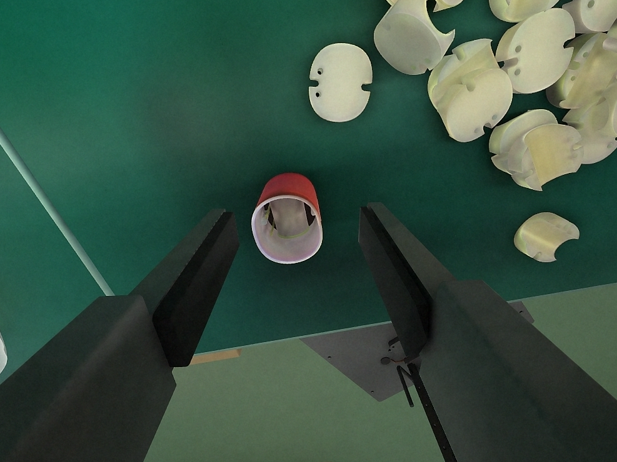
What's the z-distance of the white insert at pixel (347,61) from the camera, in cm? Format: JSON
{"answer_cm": 10.4}
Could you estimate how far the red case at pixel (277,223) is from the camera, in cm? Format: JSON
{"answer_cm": 12.4}
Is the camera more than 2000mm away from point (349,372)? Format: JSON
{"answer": false}
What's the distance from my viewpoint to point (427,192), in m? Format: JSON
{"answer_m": 0.137}
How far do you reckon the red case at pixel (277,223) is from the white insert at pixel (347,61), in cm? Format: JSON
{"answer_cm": 7.2}
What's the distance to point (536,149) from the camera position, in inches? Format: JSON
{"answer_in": 4.7}
